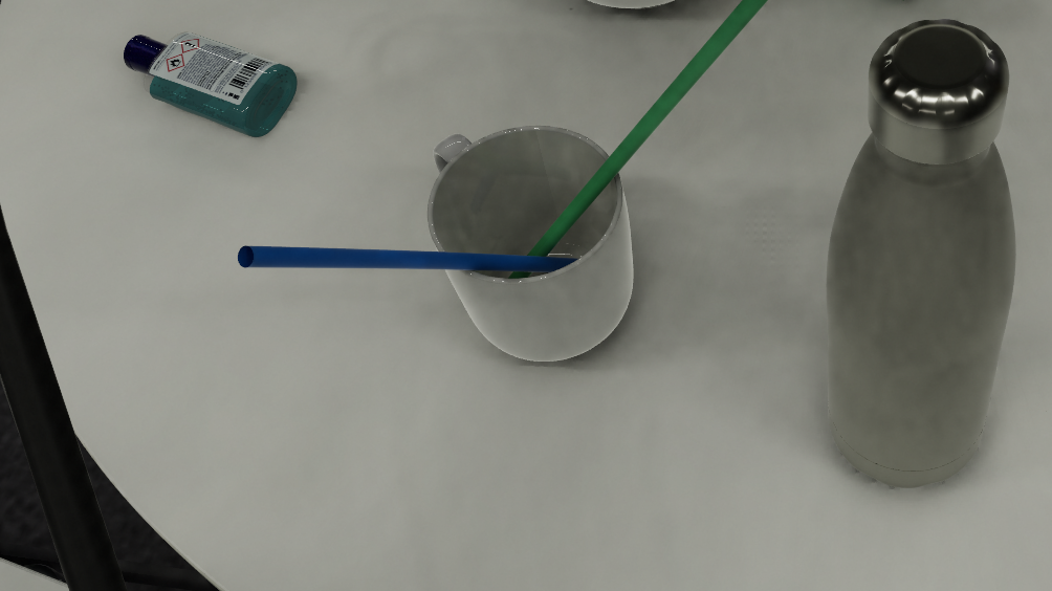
Let's figure out how wide the teal sanitizer bottle at column 201, row 85 is. Answer in inches. Round it. Return JSON.
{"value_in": 2}
Tell me how far into the scene the grey bottle at column 901, row 332 sits, measured from the camera. Answer in inches. Round it. Return JSON.
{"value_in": 18}
Sanity check: how long is the teal sanitizer bottle at column 201, row 85 really? Answer in inches. Round it. Return JSON.
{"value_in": 4}
From this vantage point, how far off is the teal sanitizer bottle at column 201, row 85? Answer in inches. Round it. Return JSON.
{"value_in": 30}
I want to know how far the teal sanitizer bottle at column 201, row 85 is from the grey bottle at column 901, row 332. Answer in inches. Round it. Return JSON.
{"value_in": 19}
